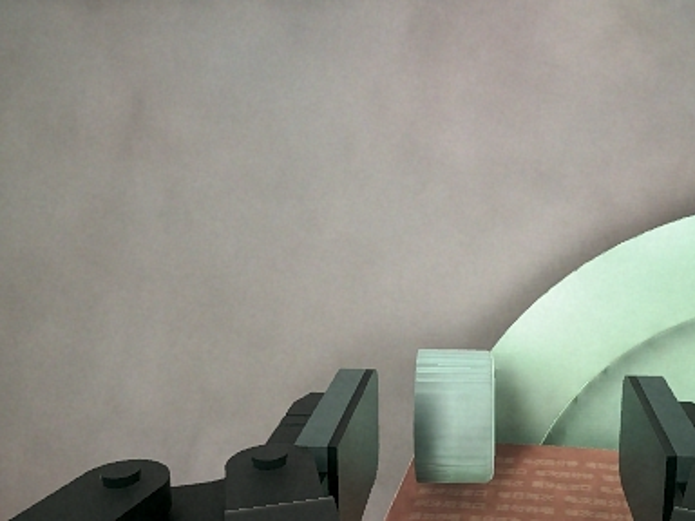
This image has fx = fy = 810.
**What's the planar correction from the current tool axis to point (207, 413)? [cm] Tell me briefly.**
It's 8.1 centimeters left and 2.7 centimeters down.

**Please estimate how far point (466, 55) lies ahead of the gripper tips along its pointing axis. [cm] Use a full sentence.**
Along the gripper's pointing direction, point (466, 55) lies ahead of the fingertips by 5.5 centimeters.

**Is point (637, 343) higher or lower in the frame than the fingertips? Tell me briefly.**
Point (637, 343) is higher in the frame.

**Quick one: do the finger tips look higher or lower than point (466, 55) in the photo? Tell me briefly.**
In the photo, the finger tips appear lower than point (466, 55).

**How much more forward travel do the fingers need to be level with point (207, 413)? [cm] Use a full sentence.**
In the gripper's forward direction, the gap from the tips to point (207, 413) measures 6.7 centimeters.

